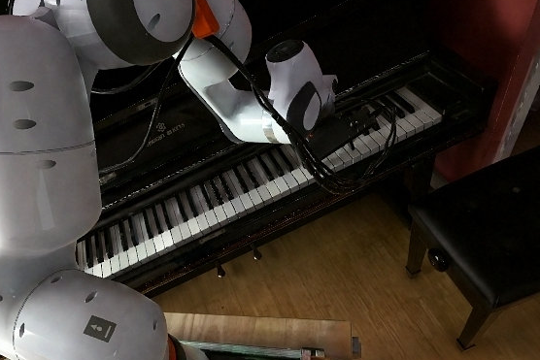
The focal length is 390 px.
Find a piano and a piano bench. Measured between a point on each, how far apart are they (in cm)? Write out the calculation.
Piano: at (451, 88), depth ≈ 95.0 cm
Piano bench: at (464, 235), depth ≈ 100.0 cm
Gap in the image plane ≈ 37.1 cm
Depth gap = 100.0 − 95.0 = 5.0 cm
Straight-line distance = √(gap in the image plane² + depth gap²) = √(37.1² + 5.0²) = 37.4 cm
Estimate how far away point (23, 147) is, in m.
0.315
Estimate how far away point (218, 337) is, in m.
0.766
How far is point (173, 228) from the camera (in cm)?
95.3
